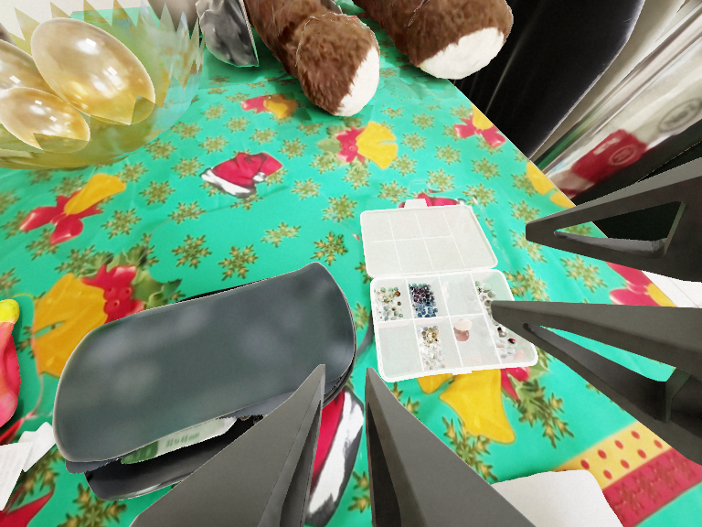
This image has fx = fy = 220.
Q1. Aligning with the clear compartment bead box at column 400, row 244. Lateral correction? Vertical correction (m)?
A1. 0.058m to the right, 0.040m up

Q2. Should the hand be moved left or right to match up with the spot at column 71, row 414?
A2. left

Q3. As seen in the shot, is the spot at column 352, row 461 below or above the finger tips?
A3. below

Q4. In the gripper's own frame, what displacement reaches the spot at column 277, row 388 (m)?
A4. 0.048m to the left, 0.040m down, 0.033m forward

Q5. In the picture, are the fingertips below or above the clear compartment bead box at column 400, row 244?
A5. below

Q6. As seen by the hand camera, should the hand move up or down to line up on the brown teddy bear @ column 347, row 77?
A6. up

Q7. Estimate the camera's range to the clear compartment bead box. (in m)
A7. 0.242m

